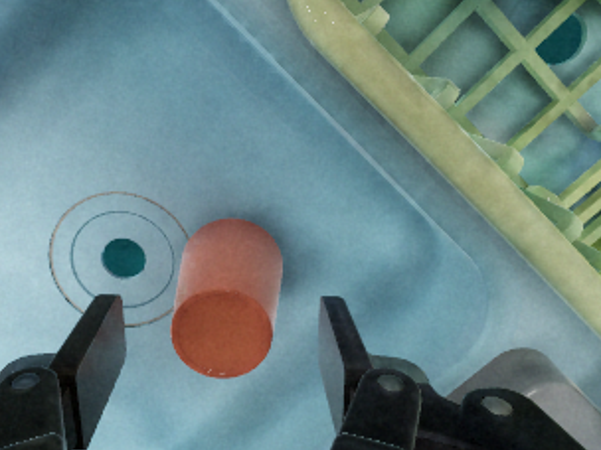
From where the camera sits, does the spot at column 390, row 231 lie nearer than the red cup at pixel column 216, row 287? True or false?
False.
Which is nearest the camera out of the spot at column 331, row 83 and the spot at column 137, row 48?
spot at column 331, row 83
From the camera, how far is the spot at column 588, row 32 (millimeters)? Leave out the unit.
180
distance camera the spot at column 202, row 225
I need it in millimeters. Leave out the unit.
187
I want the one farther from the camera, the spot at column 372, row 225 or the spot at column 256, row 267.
spot at column 372, row 225
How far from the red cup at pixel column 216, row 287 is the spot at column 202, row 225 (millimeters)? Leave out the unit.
54
